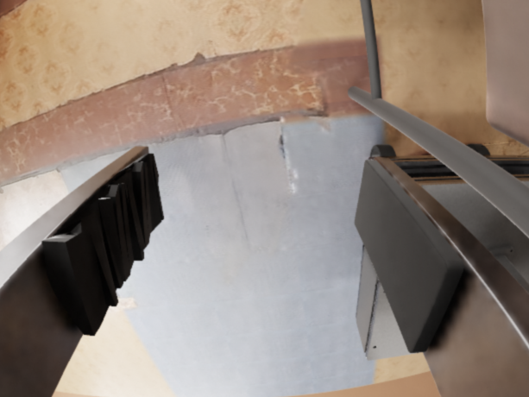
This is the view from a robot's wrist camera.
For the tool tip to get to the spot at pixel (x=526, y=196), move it 234 millimeters right, 60 millimeters down and 140 millimeters forward.
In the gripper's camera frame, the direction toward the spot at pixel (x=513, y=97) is up.
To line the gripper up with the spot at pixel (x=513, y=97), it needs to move 264 millimeters right.
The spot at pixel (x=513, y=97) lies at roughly 278 millimeters from the camera.
